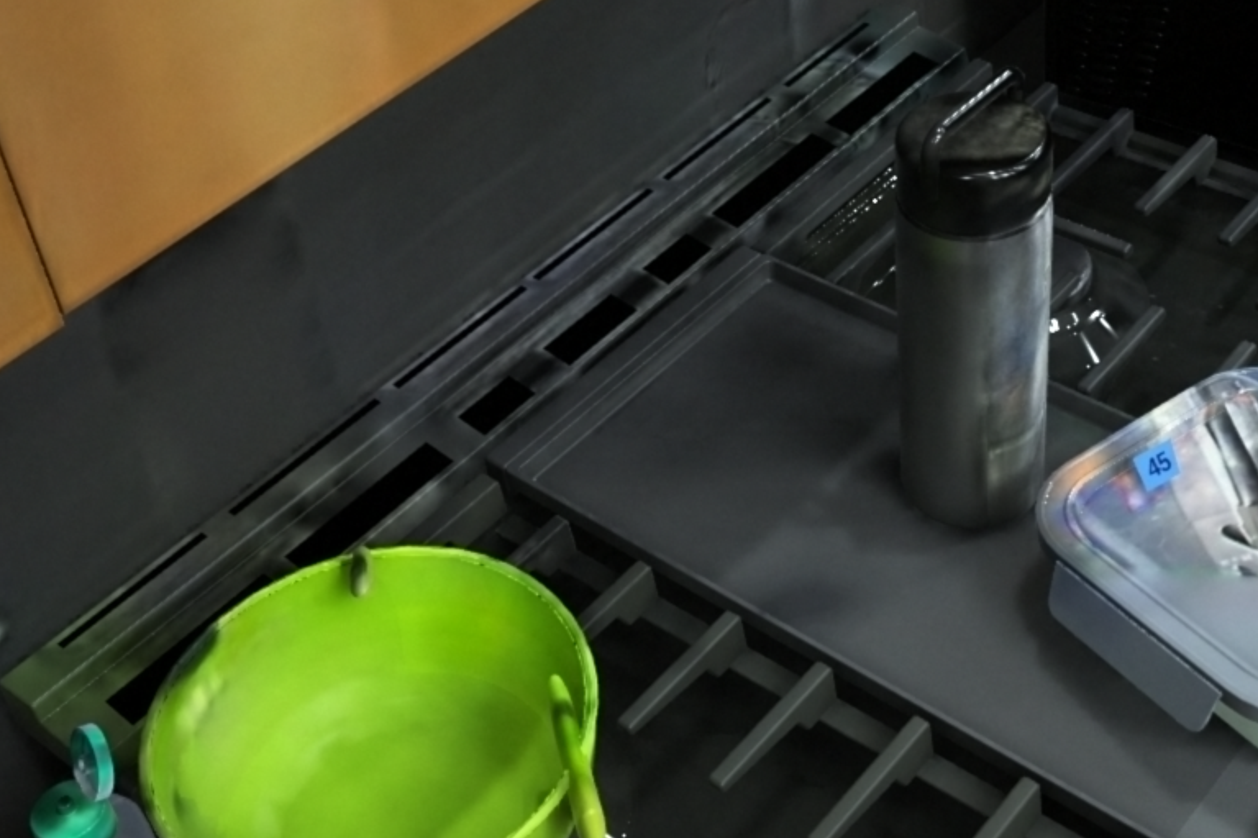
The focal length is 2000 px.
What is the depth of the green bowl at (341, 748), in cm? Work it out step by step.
True span ≈ 19.6 cm
Edges: (146, 718), (595, 718)
Span in the image = 595 - 146 = 449 px
Depth = focal length · true span / span in the image = 2000 · 19.6 / 449 = 87.3 cm
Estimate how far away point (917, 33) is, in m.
1.378
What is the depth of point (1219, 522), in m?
0.944
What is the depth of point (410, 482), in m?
1.074
